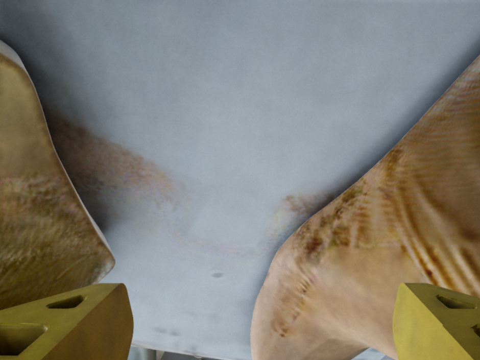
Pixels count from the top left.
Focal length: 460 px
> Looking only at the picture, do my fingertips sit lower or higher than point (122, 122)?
Lower
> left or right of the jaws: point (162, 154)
Left
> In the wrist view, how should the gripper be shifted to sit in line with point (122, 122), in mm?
Left: 54 millimetres, then up: 5 millimetres
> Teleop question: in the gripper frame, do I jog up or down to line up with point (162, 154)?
Down
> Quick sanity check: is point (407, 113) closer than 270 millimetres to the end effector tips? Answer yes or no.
Yes
